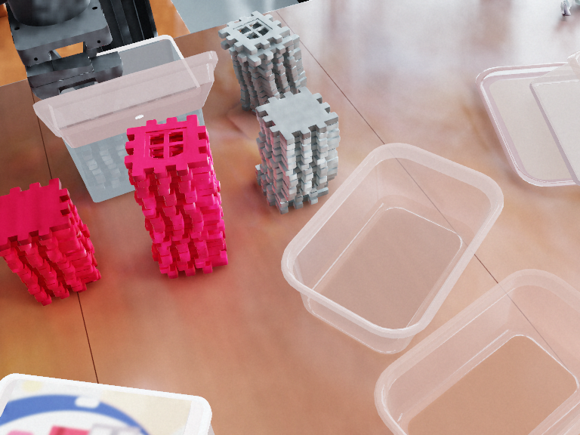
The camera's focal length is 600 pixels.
Camera distance of point (67, 297)? Answer in centimeters. No need to be exact. Use a full sentence.
The camera is separated from point (67, 297) by 48 cm.
Could you work out the distance between point (310, 63) and the plain grey tile at (288, 109)? Answer in centimeters. No need to be exact. Use a full sentence.
As the crow flies, point (310, 63) to the plain grey tile at (288, 109) is 21 cm.
Can you tell how far the grey grid block at (231, 32) is from the camera? Answer in centimeters. No need to be exact. Use a full sentence.
The grey grid block at (231, 32) is at a depth of 56 cm.
